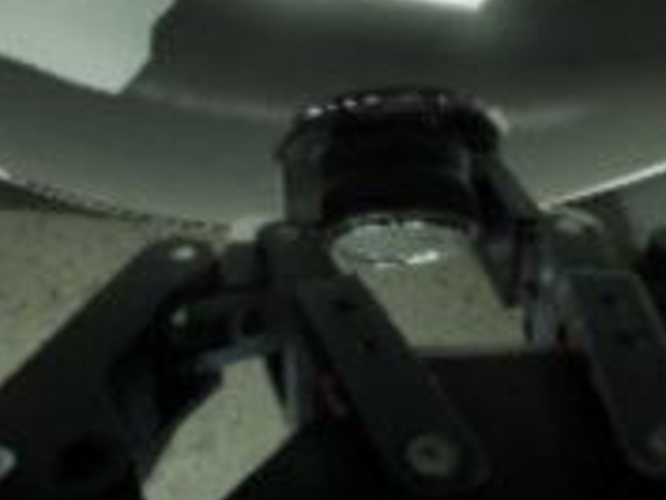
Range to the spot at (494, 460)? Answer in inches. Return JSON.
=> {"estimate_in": 3.3}
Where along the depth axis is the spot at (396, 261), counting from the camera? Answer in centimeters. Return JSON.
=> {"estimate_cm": 17.1}
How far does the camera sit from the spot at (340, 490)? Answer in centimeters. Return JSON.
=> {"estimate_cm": 8.1}
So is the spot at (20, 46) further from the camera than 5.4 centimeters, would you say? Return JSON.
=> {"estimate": true}
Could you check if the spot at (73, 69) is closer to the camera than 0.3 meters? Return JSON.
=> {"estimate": true}
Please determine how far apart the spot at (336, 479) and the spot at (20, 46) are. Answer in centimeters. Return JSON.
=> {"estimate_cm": 9.8}
